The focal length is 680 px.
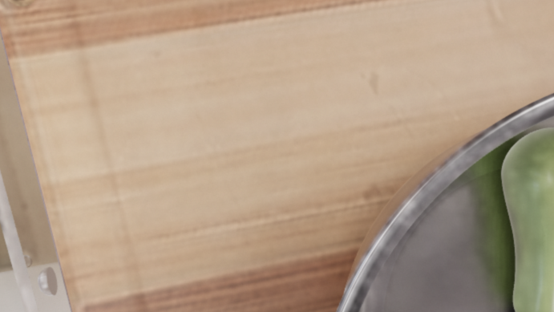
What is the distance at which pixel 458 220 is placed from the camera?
156 mm

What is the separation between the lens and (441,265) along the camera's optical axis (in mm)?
157

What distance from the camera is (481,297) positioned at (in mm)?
159

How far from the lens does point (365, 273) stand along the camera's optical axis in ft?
0.346

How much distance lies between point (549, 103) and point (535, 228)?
4.3 centimetres

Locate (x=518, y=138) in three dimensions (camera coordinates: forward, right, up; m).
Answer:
(0.152, 0.056, 0.004)

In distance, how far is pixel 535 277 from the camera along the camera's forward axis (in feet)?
0.464

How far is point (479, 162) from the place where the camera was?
15.4 centimetres

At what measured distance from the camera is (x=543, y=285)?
0.460 feet

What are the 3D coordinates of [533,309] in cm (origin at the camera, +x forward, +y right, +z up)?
(14.3, 5.7, -3.4)

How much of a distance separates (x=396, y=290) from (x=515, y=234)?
3.1 centimetres

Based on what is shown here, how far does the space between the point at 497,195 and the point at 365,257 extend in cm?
6.4

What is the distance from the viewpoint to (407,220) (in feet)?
0.344

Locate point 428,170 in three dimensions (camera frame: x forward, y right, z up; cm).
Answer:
(12.9, 2.9, -0.3)

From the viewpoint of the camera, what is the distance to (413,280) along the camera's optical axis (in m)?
0.157
